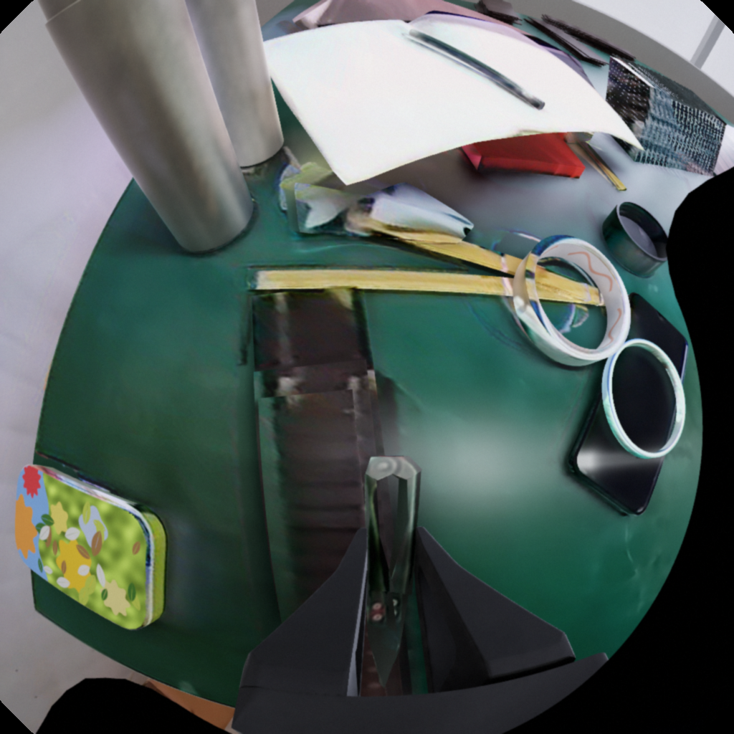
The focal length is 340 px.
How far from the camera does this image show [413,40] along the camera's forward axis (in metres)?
0.223

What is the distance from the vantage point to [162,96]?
4.22 inches

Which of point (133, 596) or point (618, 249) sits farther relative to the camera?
point (618, 249)

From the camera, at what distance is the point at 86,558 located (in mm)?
135

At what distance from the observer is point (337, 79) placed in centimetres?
19.0

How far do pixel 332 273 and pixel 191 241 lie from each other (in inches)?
4.25

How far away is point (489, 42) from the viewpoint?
0.231 meters

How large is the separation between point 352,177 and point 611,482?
0.238 metres

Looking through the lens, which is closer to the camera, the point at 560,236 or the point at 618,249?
the point at 560,236

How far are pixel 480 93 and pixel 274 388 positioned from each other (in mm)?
255

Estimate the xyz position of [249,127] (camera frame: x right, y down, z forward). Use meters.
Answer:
(-0.094, -0.191, 0.215)

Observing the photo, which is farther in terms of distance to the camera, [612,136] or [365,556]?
[612,136]

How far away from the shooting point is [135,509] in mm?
153

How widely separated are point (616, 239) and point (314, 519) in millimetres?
303

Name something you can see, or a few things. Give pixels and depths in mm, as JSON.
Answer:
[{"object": "thread snips", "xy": [383, 587], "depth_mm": 109}, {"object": "floral tin box", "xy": [86, 520], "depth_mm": 143}, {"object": "black phone", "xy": [591, 459], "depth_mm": 169}, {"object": "grey metallic bottle", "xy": [151, 125], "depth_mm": 118}]

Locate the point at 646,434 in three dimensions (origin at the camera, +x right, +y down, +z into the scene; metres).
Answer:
(0.188, 0.045, 0.172)

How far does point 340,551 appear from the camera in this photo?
15.5 cm

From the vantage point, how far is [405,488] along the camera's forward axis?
120mm
